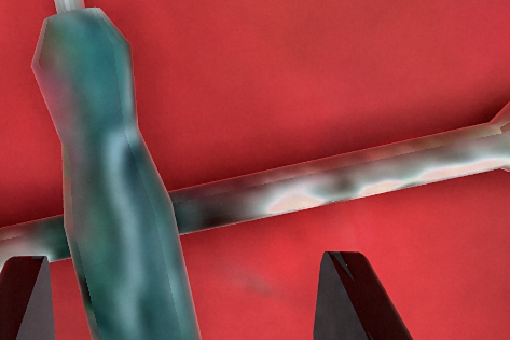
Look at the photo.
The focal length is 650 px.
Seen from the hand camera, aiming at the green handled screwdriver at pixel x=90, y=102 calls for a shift up.
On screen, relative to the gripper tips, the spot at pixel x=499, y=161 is higher.
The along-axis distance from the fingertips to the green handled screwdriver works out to 48 millimetres.
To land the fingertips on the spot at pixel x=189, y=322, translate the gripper 3 millimetres to the right, 33 millimetres down and 38 millimetres forward.
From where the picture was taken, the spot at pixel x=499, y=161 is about 172 millimetres away.
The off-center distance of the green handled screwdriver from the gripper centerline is 21 millimetres to the left.
